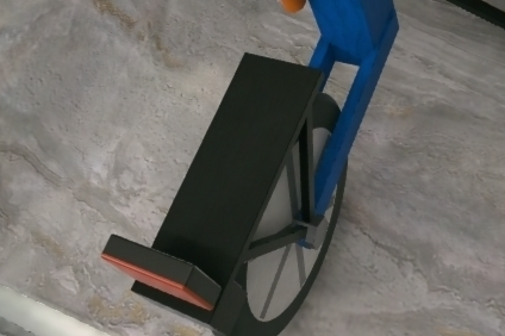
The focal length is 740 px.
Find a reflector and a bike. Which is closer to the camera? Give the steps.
Reflector: pixel (186, 287), depth ≈ 23.1 cm
Bike: pixel (285, 215), depth ≈ 31.5 cm
Comparison: 23.1 < 31.5
Answer: reflector
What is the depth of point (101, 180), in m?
0.451
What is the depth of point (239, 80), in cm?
29.0
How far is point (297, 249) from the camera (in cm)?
33.9
